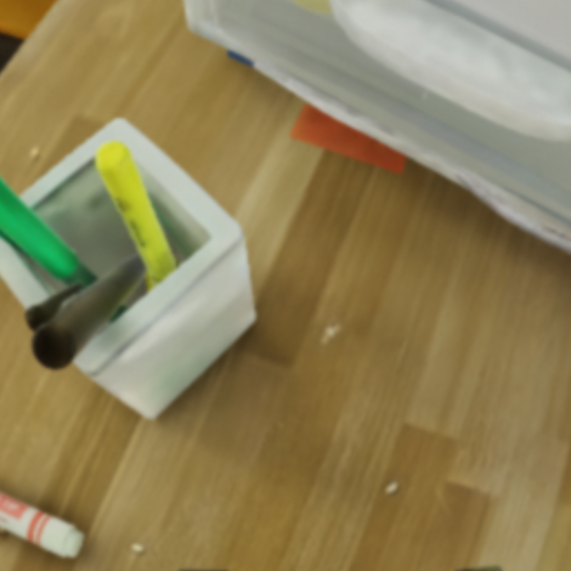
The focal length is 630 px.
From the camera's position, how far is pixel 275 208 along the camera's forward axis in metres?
0.308

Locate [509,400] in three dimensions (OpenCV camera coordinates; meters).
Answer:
(0.102, 0.054, 0.276)

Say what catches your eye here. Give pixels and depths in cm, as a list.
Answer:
- yellow pen [119,186]: 15.6 cm

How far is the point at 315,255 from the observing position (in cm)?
30.0

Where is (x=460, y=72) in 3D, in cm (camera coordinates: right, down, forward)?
(5.3, -6.4, 17.9)

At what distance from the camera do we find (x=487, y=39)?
18.1 cm

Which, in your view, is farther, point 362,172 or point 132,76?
point 132,76

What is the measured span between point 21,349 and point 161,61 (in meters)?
0.177

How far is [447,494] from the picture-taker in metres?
0.262

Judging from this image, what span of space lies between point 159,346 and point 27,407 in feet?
0.351

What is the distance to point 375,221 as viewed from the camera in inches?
12.06

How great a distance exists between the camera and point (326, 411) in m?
0.275

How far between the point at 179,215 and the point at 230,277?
2.8 cm

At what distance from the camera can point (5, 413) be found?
0.272 metres

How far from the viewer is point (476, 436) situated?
10.65 inches

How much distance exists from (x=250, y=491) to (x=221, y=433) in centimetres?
2.8
